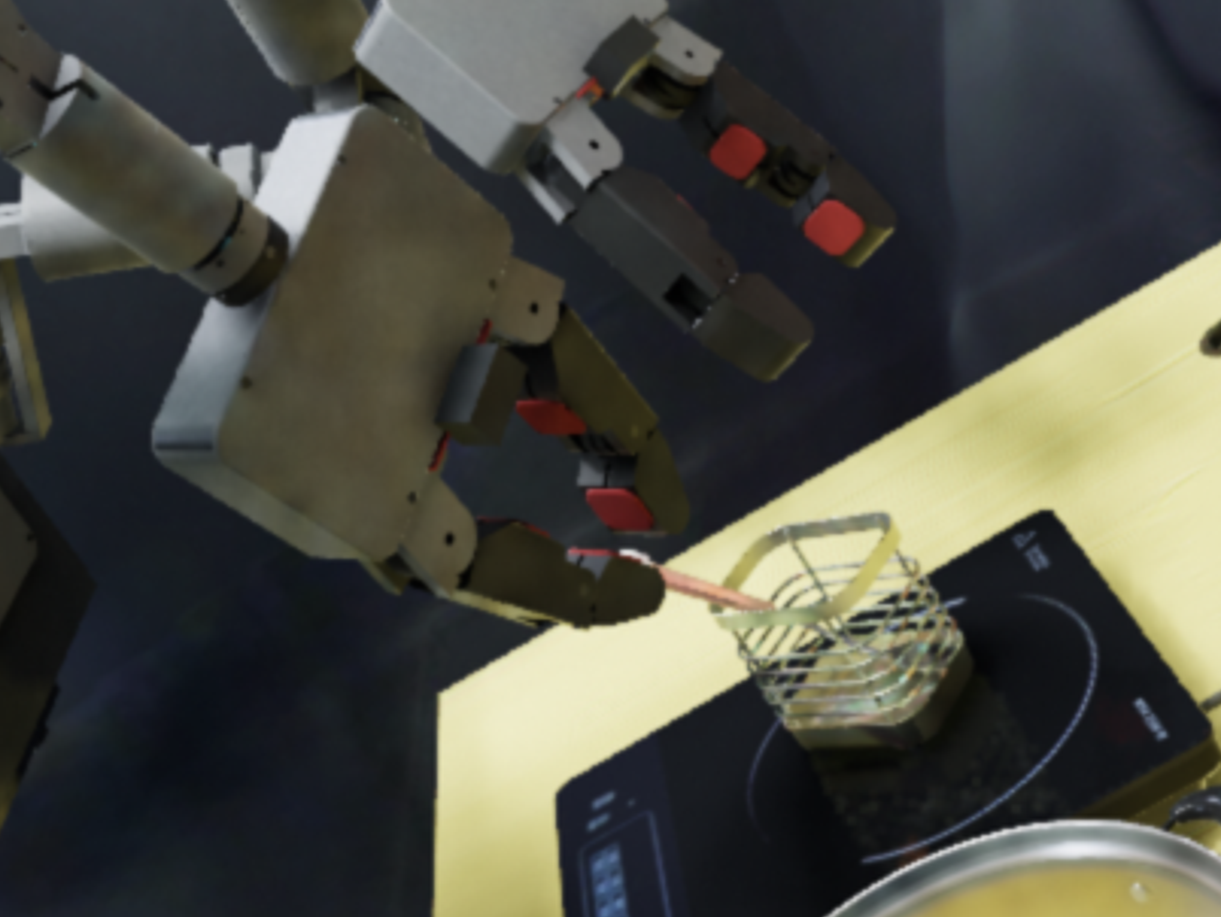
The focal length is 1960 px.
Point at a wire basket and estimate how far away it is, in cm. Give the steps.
Position in the image: (836, 709)
Edges: (776, 528), (919, 746)
Size in pixels = √((919 − 776)² + (746 − 528)²) = 261 px
Real size ≈ 14.3 cm
Distance from the camera = focal length × real size / size in pixels = 1960 × 14.3 / 261 = 107.4 cm
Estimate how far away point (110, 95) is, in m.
0.763
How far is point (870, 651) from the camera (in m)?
1.040
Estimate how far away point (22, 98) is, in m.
0.744
